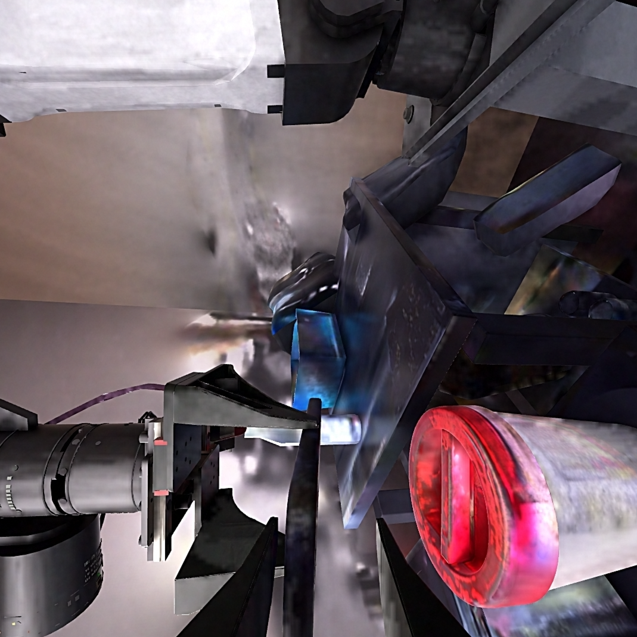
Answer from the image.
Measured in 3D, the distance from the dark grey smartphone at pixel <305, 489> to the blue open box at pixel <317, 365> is 618 mm.
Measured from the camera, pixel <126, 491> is 191 mm away.
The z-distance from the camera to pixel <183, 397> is 173 mm.
